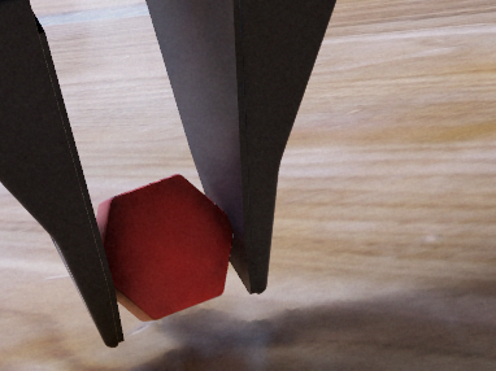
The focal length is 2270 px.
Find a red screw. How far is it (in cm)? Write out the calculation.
Location: (183, 235)
Opposite edges: (145, 184), (190, 307)
Apparent size = sqrt((190 - 145)**2 + (307 - 184)**2) = 131 px
Actual size ~ 2.2 cm
Depth = focal length * actual size / apparent size = 2270 * 2.2 / 131 = 38.1 cm
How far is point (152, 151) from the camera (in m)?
0.595
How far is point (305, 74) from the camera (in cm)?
36.0
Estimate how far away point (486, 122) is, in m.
0.501
